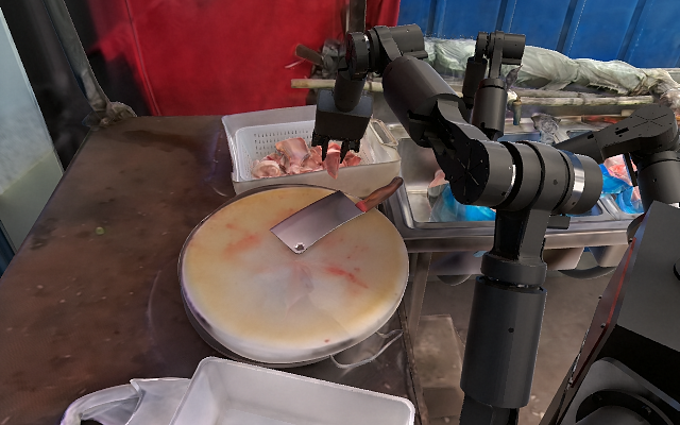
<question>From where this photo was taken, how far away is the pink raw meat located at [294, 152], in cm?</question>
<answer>129.1 centimetres</answer>
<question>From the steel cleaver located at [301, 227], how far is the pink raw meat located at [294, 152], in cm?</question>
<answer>34.1 centimetres</answer>
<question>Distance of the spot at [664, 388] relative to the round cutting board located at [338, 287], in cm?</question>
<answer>49.4 centimetres</answer>
